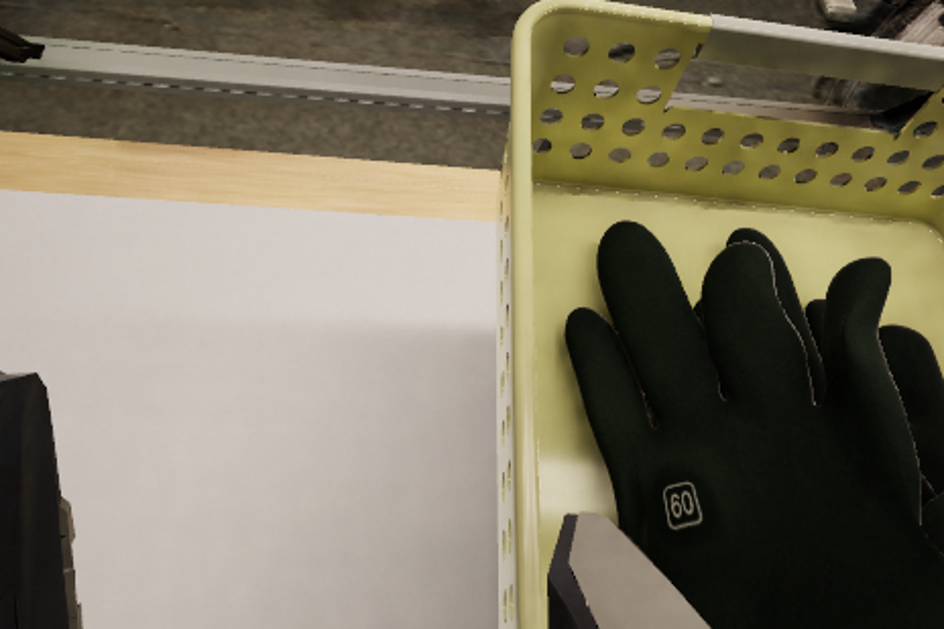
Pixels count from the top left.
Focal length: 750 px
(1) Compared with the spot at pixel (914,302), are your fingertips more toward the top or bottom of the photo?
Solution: Bottom
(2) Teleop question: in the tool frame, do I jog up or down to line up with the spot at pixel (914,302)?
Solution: Down
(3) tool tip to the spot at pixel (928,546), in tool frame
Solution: 12.7 cm right, 5.9 cm down, 9.1 cm forward
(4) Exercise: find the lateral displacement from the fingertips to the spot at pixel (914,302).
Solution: 17.8 cm right
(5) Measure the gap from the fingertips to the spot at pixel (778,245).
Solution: Approximately 23.8 cm
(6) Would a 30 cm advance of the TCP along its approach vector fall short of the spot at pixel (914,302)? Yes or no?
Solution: No
